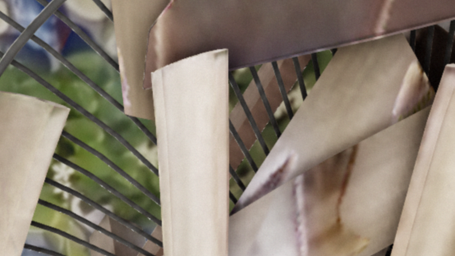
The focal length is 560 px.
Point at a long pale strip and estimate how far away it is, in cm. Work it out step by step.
Position in the image: (181, 104)
Edge pixels: (162, 237), (228, 236)
Span in the image = √((228 − 162)² + (237 − 236)²) = 66 px
Actual span ≈ 1.8 cm
Distance = focal length × actual span ÷ span in the image = 560 × 1.8 ÷ 66 = 15.3 cm
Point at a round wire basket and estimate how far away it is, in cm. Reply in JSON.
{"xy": [8, 57], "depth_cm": 15.8}
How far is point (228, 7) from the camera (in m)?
0.149
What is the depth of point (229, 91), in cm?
43.6
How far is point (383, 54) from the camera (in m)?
0.159
